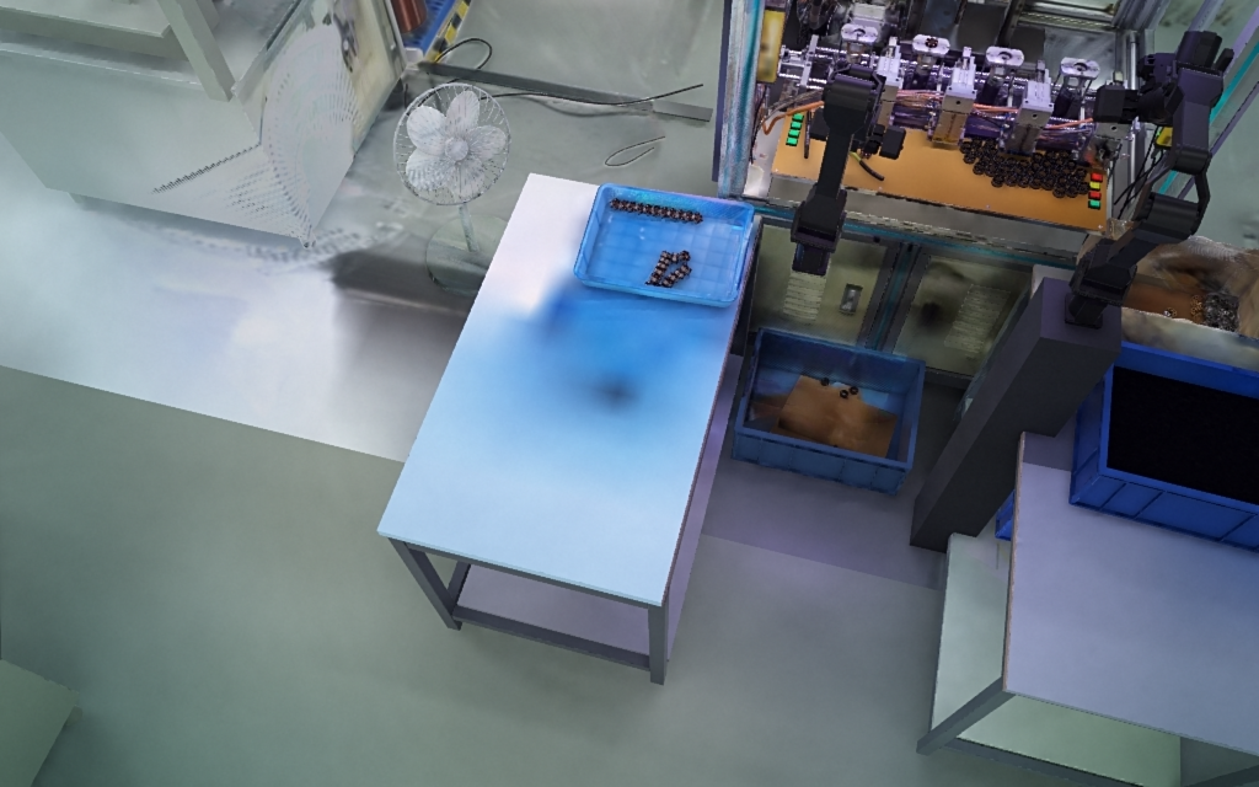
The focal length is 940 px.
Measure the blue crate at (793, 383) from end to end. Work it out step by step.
Physical size ≈ 48.4 cm
Edges: (742, 393), (917, 429)
Apparent size = √((917 − 742)² + (429 − 393)²) = 179 px
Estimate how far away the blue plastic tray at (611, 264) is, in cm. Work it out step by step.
Physical size ≈ 38.4 cm
Edges: (584, 231), (746, 256)
Apparent size = √((746 − 584)² + (256 − 231)²) = 164 px
Distance from the camera = focal length × physical size ÷ apparent size = 940 × 38.4 ÷ 164 = 220.1 cm
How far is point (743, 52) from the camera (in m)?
1.945
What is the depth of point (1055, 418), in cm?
190.3
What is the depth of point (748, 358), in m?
2.914
